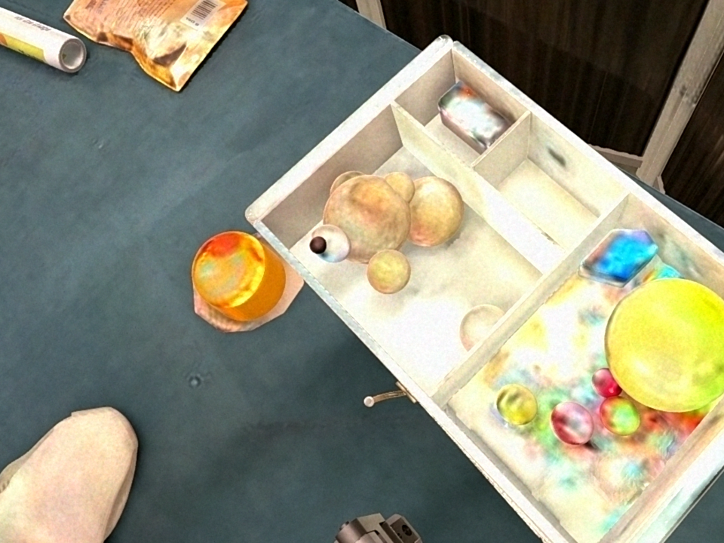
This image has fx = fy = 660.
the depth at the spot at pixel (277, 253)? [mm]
570
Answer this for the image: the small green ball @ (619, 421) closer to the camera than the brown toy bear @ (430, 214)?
yes
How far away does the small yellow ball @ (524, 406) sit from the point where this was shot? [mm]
268
